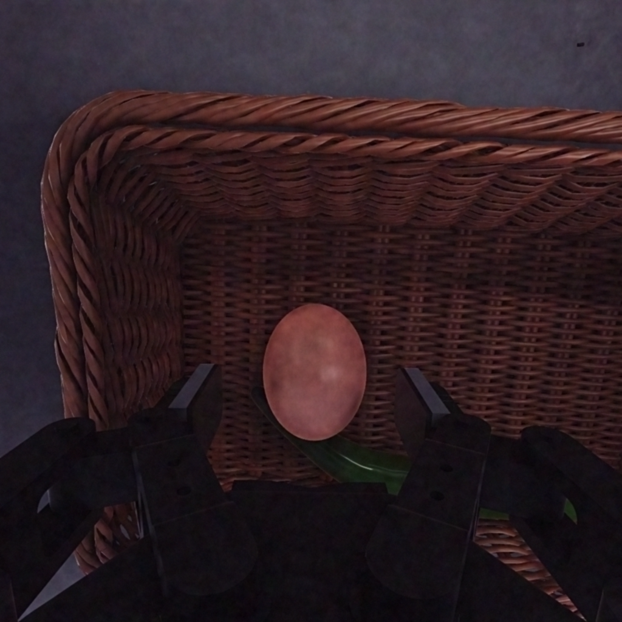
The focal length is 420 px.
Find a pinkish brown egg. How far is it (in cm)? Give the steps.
Location: (330, 365)
Endpoints: (314, 303), (314, 440)
Apparent span = 440 − 303 = 137 px
True span ≈ 5.5 cm
Distance = focal length × true span ÷ apparent span = 420 × 5.5 ÷ 137 = 16.9 cm
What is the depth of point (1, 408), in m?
0.222
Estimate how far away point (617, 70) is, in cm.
18.3
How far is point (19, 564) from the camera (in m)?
0.079
